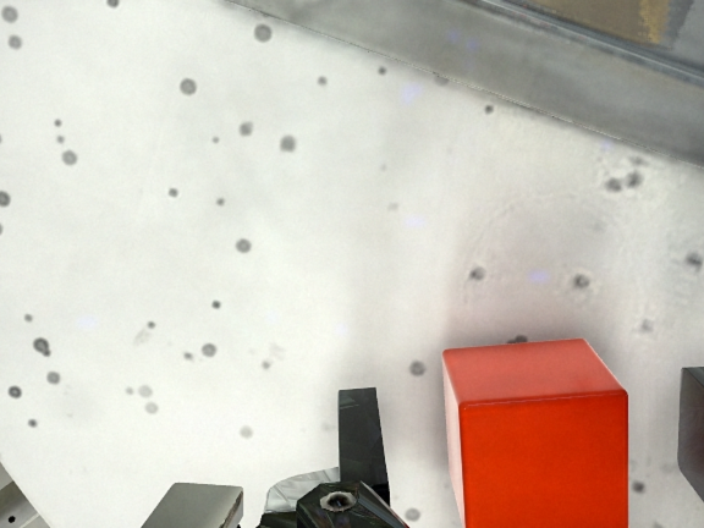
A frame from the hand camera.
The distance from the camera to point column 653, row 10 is 23 cm.
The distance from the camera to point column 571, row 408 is 15 cm.
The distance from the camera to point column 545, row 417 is 15 cm.
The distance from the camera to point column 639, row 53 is 23 cm.
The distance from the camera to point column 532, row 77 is 16 cm.
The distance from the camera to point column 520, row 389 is 16 cm.
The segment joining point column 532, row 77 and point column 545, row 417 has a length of 6 cm.
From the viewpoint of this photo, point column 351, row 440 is 14 cm away.
